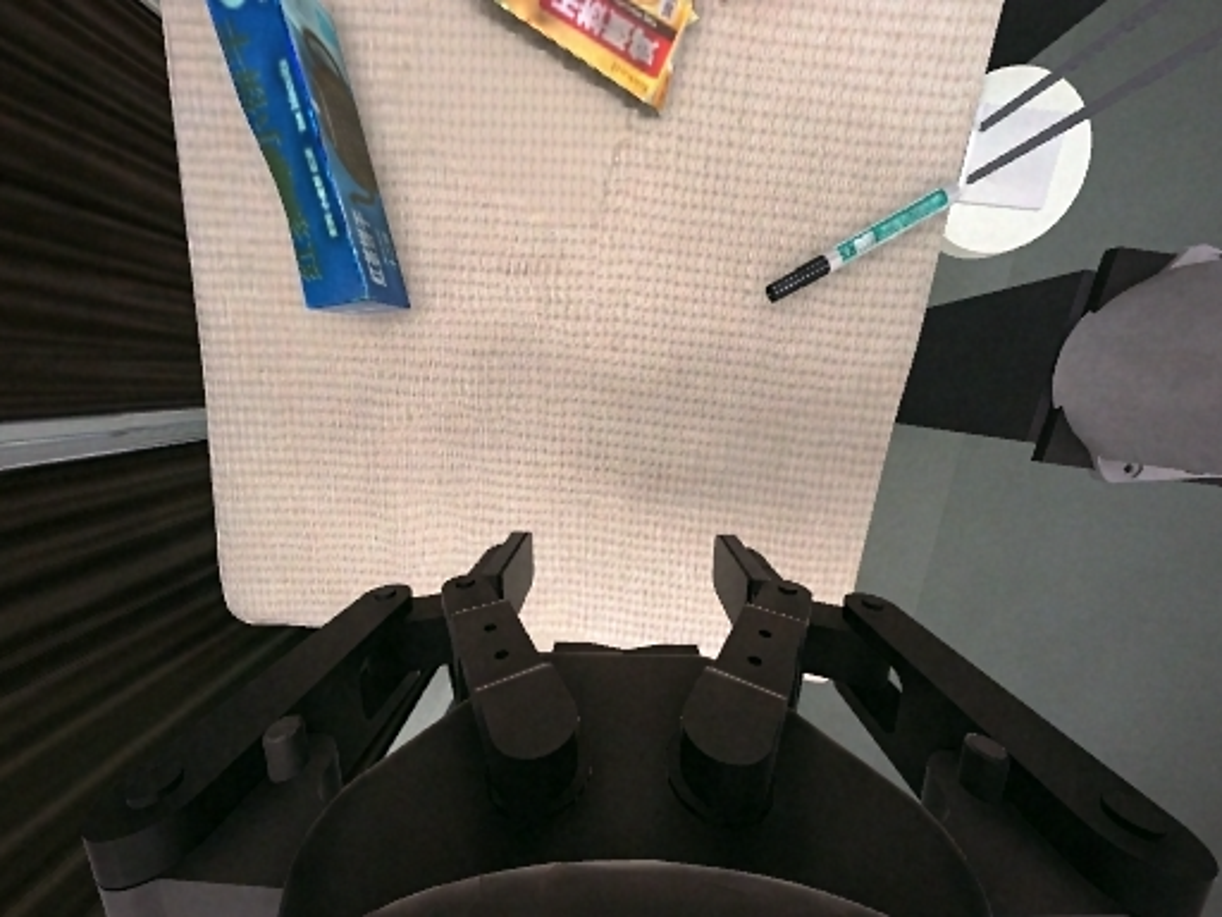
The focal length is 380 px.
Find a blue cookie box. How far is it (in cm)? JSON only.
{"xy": [299, 127], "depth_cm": 24.6}
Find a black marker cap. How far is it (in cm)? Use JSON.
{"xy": [786, 282], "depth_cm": 29.3}
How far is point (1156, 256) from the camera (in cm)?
29.3
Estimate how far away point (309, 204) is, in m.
0.256
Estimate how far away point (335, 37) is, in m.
0.275
